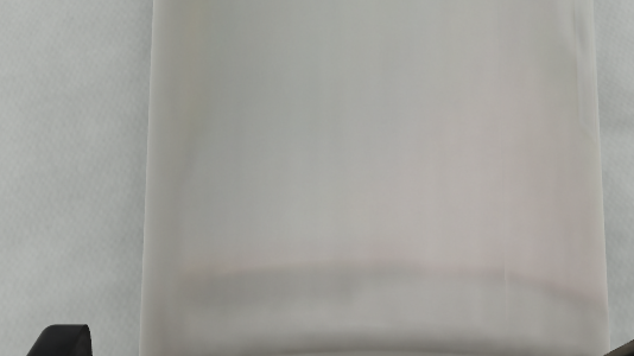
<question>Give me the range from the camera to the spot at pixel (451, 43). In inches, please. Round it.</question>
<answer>7 inches</answer>
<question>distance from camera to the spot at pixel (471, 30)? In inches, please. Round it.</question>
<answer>7 inches</answer>
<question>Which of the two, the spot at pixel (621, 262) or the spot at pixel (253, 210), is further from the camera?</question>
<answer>The spot at pixel (621, 262)</answer>
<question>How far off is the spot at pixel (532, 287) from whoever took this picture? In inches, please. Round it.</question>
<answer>6 inches</answer>
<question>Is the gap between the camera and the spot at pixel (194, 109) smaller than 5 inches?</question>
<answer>No</answer>
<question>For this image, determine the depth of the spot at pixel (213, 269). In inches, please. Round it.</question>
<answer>6 inches</answer>
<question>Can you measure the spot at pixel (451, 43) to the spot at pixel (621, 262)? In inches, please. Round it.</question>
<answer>4 inches</answer>
